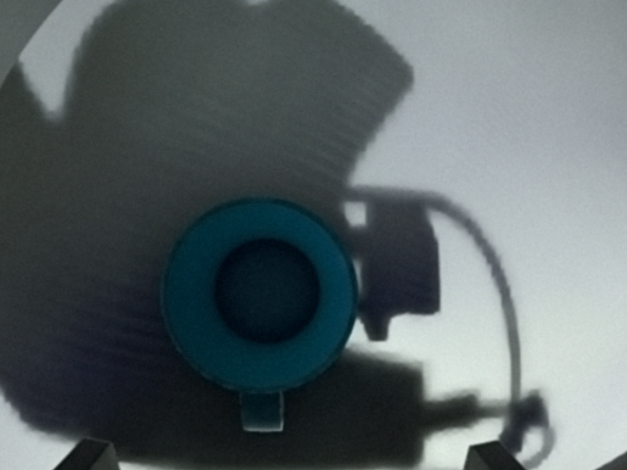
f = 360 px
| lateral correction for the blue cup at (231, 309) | left |
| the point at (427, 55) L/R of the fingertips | right |
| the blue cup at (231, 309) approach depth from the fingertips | 0.07 meters |
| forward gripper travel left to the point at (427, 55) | 0.09 meters |
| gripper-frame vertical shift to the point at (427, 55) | 0.14 meters up |
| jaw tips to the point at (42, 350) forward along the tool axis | 0.06 meters |
